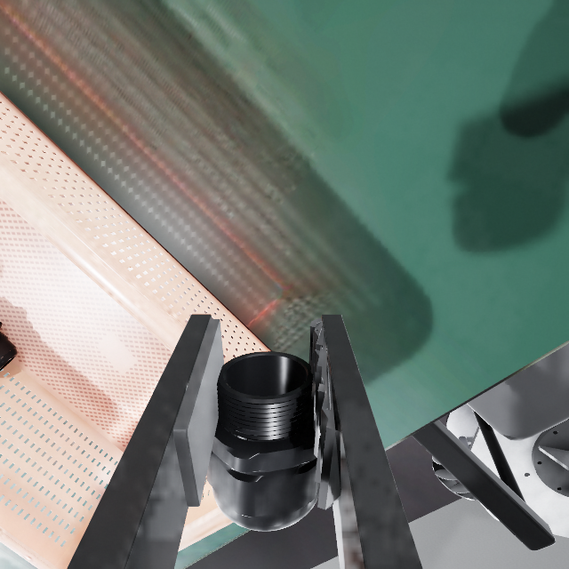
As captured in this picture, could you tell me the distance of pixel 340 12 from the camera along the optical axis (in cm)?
18.5

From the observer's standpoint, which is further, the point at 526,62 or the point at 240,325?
the point at 240,325

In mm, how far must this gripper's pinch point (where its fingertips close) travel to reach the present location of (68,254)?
102

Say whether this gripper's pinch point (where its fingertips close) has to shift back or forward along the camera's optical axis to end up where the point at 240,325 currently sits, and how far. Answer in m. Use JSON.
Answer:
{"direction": "forward", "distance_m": 0.135}

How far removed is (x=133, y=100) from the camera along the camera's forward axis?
0.22 metres

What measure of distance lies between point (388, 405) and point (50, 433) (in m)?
0.29

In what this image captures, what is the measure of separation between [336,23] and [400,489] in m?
1.47

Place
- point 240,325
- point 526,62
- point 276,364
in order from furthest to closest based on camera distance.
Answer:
point 240,325
point 526,62
point 276,364

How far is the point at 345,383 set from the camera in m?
0.09

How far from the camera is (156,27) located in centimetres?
20.2

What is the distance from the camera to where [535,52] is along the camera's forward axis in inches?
6.98

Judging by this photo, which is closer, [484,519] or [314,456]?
[314,456]

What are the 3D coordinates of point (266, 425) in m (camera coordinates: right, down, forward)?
(-0.005, 0.041, 0.105)

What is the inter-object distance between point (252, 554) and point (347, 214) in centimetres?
187.7

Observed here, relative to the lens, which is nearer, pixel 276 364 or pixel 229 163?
pixel 276 364

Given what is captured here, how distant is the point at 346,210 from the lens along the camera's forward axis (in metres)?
0.22

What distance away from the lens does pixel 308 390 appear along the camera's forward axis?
11.1 cm

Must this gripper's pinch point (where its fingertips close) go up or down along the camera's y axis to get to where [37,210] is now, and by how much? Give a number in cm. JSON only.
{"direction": "up", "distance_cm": 5.4}

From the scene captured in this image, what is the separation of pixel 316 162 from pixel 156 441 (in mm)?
181

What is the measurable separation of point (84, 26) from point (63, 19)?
1.3cm

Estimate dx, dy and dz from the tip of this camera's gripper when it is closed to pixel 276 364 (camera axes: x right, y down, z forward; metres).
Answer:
(0.003, 0.006, 0.007)

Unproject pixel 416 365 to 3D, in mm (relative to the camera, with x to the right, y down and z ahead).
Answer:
(93, 57, 256)

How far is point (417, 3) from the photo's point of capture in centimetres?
17.8

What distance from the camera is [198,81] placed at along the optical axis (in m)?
0.21

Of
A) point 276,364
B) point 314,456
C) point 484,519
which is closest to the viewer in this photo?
point 314,456

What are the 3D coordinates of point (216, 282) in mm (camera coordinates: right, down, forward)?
(-48, -2, 259)

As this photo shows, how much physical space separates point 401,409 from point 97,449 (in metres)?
0.27
